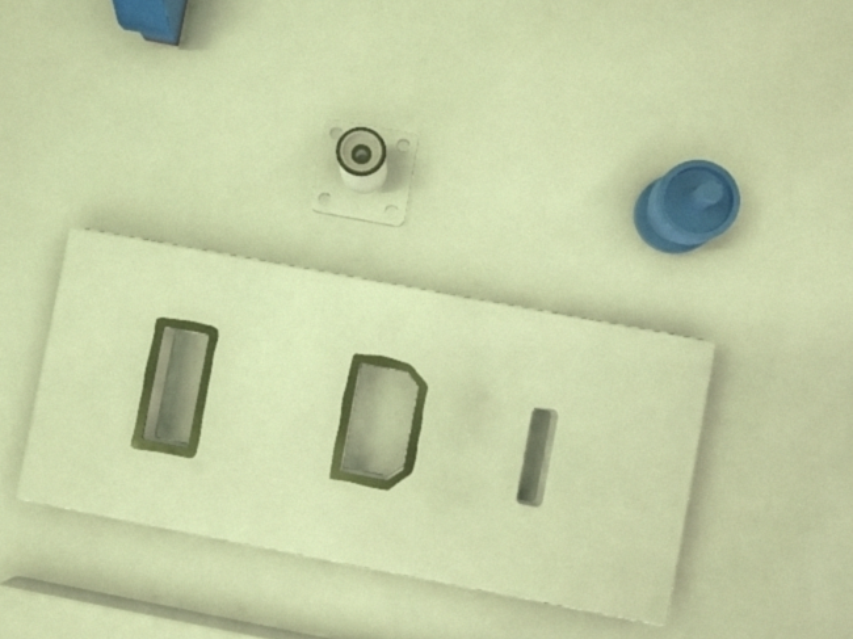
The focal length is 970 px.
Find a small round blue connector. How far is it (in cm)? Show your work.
Position in the image: (688, 200)
Opposite edges: (639, 235), (733, 179)
Span in the image = sqrt((733 - 639)^2 + (235 - 179)^2) = 109 px
Physical span ≈ 1.9 cm
Distance from the camera = focal length * physical span / span in the image = 970 * 1.9 / 109 = 16.9 cm
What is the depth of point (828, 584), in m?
0.173
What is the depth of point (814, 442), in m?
0.174
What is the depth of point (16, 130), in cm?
18.4
